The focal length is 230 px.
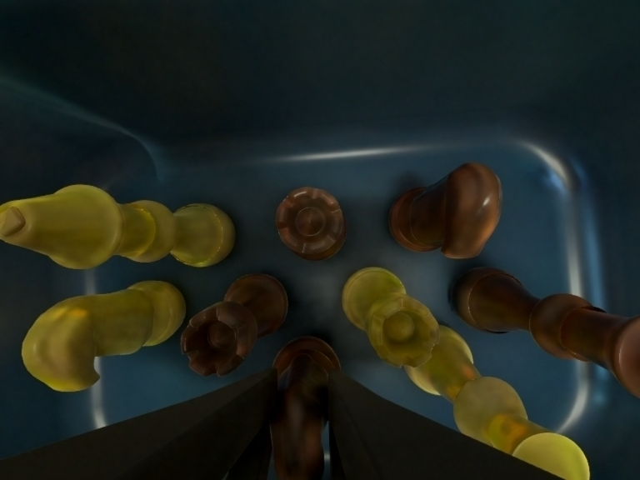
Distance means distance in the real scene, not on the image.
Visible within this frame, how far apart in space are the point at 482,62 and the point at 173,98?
3.69 inches

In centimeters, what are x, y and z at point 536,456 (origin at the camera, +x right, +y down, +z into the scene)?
(4.2, 4.2, 4.4)

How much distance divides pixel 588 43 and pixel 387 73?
0.179 ft

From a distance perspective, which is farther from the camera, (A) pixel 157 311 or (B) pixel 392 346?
(A) pixel 157 311

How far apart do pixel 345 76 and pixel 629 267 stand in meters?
0.12

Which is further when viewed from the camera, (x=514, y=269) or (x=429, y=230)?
(x=514, y=269)

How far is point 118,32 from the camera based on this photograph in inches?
2.07

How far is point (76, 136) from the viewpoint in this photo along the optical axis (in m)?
0.08

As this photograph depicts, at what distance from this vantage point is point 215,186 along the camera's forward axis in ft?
0.32

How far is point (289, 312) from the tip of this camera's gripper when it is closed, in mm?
32

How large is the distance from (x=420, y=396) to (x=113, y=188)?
15.8cm

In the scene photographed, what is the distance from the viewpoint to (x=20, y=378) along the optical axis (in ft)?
0.26

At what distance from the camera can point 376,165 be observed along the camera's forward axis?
0.321 feet

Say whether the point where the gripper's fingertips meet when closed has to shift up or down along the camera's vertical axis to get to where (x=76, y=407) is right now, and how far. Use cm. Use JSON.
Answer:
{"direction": "down", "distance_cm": 2.2}

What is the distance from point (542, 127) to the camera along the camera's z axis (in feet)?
0.30

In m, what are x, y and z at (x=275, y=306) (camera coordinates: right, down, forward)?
(-0.016, 0.025, 0.085)

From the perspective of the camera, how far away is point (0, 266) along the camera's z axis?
77 millimetres

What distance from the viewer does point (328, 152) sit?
97 millimetres

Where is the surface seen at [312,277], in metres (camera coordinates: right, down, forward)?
(-0.003, 0.016, 0.097)

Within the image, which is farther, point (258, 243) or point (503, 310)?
point (258, 243)

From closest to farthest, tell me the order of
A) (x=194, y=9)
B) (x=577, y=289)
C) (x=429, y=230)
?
(x=194, y=9)
(x=429, y=230)
(x=577, y=289)

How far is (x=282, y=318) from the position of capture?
89 millimetres

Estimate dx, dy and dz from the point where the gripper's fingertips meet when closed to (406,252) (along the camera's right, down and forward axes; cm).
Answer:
(4.2, -4.0, 2.7)

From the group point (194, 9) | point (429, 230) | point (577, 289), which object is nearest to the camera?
point (194, 9)

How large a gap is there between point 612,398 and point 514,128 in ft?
0.37

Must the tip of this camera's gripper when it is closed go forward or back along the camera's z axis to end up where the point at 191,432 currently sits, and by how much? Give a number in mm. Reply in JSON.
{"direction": "back", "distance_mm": 44}

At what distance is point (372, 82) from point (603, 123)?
85mm
